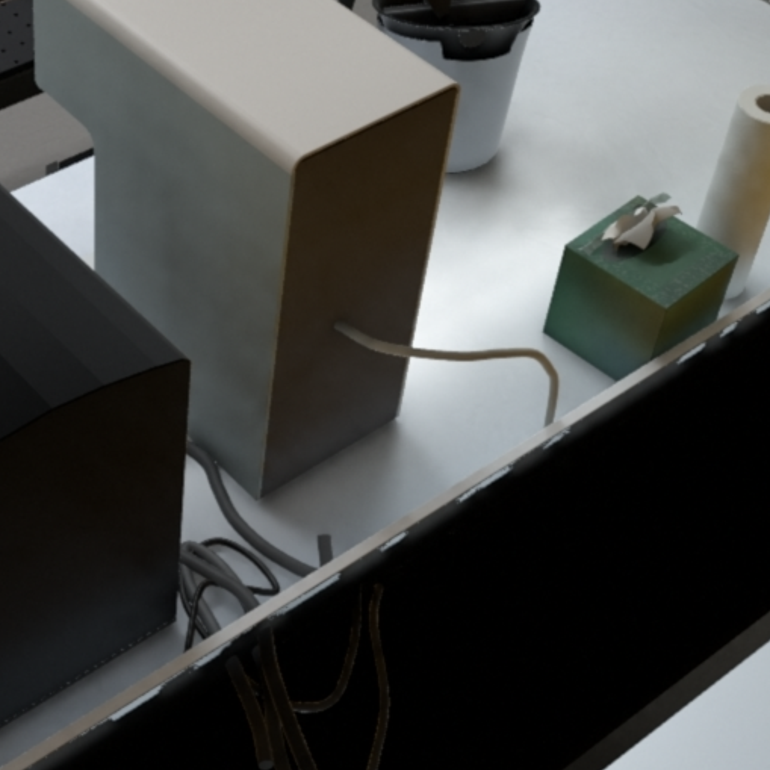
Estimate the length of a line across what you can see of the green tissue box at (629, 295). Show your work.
True size ≈ 16.2 cm
Opposite edges: (578, 356), (689, 225)
Size in pixels = √((689 - 578)² + (356 - 225)²) = 172 px
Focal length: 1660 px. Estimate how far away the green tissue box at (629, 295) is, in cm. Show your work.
Depth = focal length · true size / size in pixels = 1660 · 16.2 / 172 = 156.3 cm
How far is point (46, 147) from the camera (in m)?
3.20
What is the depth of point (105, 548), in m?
1.23
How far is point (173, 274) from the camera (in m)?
1.41
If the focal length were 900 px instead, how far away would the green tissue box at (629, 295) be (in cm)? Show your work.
Depth = focal length · true size / size in pixels = 900 · 16.2 / 172 = 84.8 cm
